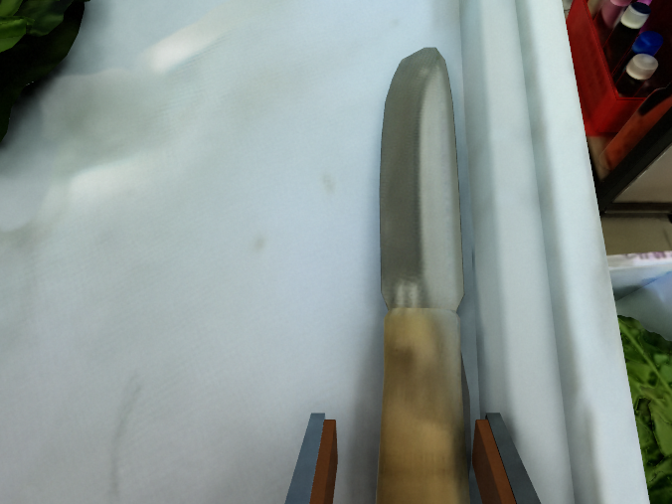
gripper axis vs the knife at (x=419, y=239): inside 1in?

No.

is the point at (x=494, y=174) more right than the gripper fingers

Yes.

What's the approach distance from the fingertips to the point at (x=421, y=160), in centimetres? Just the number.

7

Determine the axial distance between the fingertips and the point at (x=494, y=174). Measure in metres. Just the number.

0.05

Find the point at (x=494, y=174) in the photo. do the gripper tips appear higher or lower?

Lower.

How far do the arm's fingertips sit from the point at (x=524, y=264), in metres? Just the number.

0.06

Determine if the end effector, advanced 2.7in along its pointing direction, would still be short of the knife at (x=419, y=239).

No.

